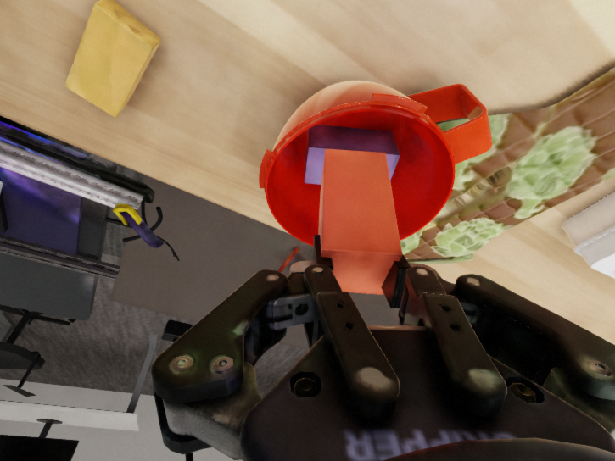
(1) I want to know how far the surface at [447, 5] is from the camera. I need it in inches.
Solution: 8in
(2) Q: distance between the yellow block @ [116, 47] and the red block @ [352, 202], in inches?
Solution: 8in
(3) How far is the surface at [510, 366] from me, looking through this camera, in inches?
Solution: 4in
